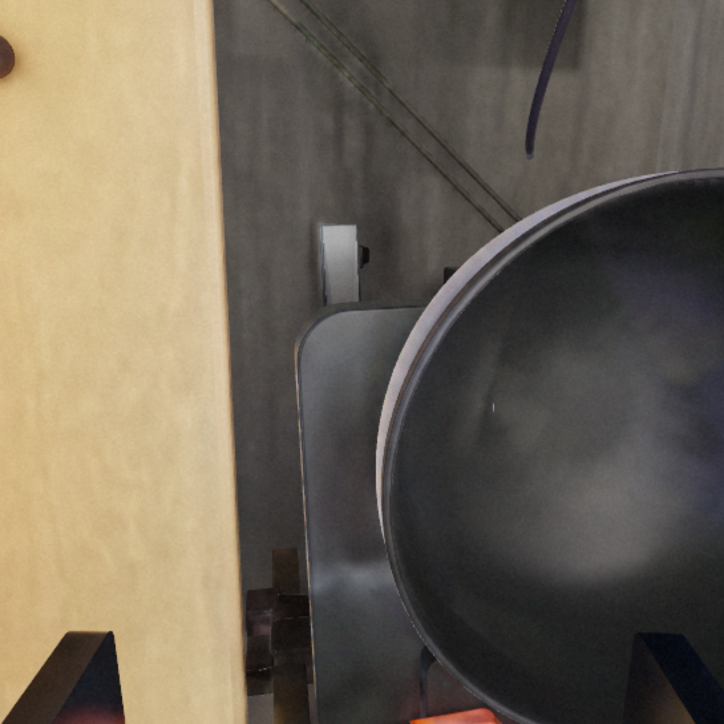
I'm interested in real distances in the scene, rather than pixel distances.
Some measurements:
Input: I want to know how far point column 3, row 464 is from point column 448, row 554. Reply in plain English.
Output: About 18.3 centimeters.
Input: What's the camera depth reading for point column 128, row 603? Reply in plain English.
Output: It's roughly 28.7 centimeters from the lens.
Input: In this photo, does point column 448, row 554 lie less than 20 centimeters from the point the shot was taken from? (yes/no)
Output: No
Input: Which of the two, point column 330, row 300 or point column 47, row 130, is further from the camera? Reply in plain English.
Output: Point column 330, row 300, I'd say.
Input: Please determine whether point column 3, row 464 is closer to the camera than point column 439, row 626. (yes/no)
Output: No
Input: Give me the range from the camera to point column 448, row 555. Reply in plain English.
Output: Estimated at 24.1 centimeters.
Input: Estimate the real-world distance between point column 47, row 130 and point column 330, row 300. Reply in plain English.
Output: About 69.3 centimeters.
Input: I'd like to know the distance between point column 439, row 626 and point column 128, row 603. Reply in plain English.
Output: Close to 15.6 centimeters.
